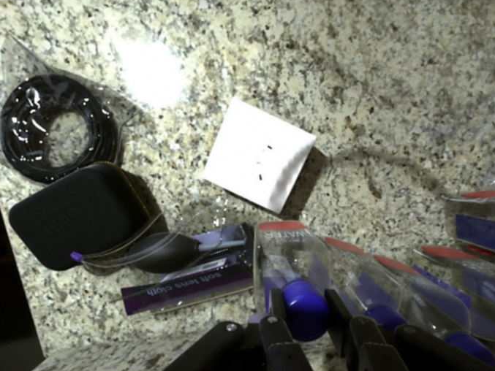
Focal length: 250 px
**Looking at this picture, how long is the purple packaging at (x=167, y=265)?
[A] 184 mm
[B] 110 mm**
[A] 184 mm

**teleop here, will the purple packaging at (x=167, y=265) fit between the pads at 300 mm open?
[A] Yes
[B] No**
[A] Yes

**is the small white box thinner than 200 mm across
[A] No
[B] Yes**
[B] Yes

